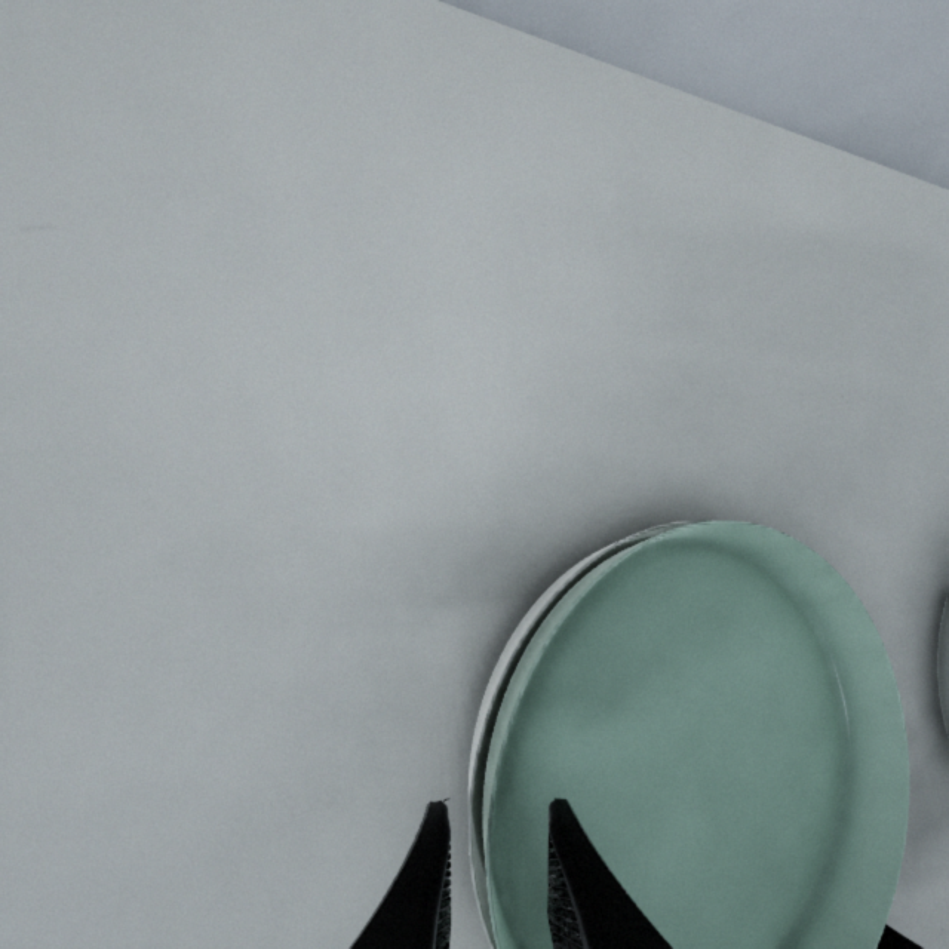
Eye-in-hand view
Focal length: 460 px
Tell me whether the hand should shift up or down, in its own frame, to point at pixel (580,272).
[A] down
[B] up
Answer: B
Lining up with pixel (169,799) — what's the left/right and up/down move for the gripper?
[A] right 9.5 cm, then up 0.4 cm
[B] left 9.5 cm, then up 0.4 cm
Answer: B
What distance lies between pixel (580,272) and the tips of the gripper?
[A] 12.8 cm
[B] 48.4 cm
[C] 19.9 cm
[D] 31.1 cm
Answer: C
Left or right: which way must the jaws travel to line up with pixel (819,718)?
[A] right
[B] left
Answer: A
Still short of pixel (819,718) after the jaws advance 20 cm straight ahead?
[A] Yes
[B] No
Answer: B
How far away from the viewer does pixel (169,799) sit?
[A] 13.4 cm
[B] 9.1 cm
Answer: A
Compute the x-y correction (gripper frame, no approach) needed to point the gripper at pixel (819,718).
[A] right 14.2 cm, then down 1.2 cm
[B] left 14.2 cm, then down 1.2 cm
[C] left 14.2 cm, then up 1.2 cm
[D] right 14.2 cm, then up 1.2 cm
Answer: A
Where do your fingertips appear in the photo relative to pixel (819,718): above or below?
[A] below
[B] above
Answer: A
